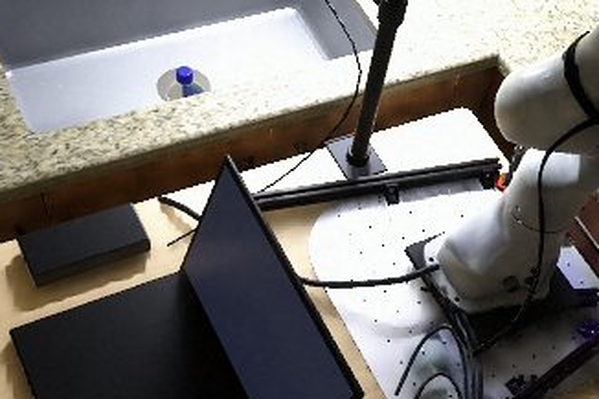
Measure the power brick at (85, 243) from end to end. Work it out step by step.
Real span ≈ 17.9 cm
Endpoints: (26, 263), (143, 224)
Span in the image = √((143 − 26)² + (263 − 224)²) = 123 px
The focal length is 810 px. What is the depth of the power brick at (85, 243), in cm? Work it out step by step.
Distance = focal length × real span / span in the image = 810 × 17.9 / 123 = 117.9 cm
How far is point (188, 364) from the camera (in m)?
1.156
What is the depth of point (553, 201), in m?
1.128
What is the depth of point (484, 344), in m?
1.210
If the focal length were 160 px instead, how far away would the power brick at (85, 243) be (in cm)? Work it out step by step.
Distance = focal length × real span / span in the image = 160 × 17.9 / 123 = 23.3 cm
